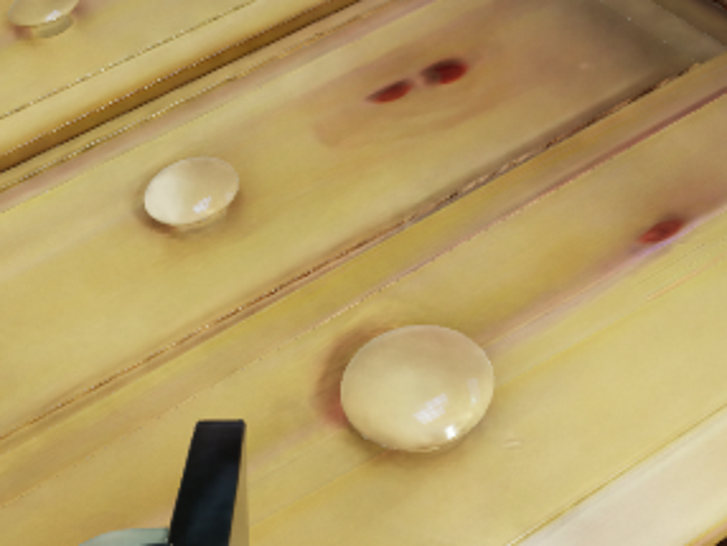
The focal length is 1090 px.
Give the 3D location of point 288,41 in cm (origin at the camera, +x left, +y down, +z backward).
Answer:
(4.4, -13.4, -63.7)

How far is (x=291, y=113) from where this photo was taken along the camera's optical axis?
21.91 inches

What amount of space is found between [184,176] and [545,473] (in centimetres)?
25.4

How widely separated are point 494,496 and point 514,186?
5.18 inches

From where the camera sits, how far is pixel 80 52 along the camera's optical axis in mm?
646

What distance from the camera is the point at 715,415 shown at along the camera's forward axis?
0.316m

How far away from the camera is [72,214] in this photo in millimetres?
529

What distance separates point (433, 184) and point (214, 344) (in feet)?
0.560

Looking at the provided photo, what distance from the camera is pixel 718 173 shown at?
1.243 ft

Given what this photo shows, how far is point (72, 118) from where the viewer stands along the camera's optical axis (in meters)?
0.611

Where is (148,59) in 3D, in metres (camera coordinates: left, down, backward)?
(0.124, -0.123, -0.633)

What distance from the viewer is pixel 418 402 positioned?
1.004ft

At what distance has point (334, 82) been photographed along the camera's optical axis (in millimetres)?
568

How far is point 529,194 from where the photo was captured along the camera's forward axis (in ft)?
1.281

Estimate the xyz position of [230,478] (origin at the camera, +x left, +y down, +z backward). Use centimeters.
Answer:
(1.7, 2.6, -13.6)
